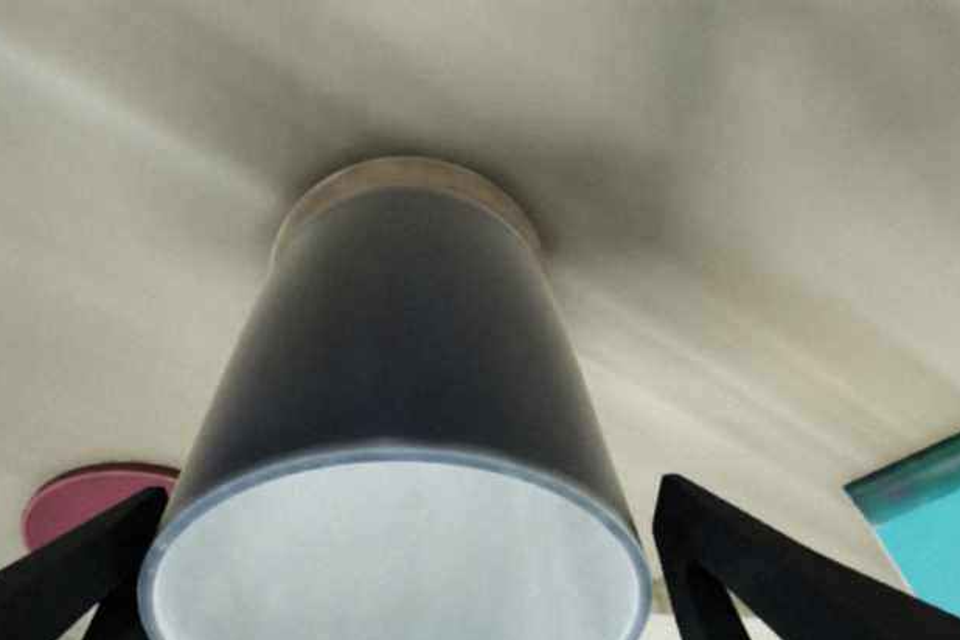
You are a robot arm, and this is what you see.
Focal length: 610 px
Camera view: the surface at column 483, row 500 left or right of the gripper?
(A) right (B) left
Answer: A
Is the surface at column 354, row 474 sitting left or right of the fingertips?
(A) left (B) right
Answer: A
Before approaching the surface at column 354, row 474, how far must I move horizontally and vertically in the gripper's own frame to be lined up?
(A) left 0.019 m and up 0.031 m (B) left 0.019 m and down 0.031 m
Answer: B
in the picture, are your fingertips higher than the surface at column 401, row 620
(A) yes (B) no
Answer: A
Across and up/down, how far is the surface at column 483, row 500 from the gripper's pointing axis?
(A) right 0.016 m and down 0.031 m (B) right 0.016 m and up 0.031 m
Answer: A
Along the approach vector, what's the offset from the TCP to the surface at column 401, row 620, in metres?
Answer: 0.007 m.
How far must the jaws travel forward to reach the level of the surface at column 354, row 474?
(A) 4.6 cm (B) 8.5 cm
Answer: A
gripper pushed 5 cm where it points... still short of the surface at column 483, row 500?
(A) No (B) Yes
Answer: A
